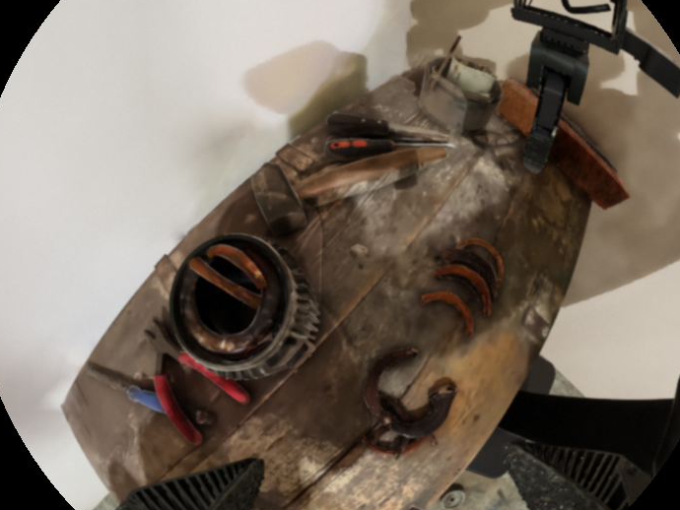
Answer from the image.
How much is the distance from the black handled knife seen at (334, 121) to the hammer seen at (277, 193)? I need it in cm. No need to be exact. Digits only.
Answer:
17
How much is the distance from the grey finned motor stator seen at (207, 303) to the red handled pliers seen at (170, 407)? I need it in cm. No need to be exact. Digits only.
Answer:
17
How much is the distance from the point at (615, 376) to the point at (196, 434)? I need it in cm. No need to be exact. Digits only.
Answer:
164
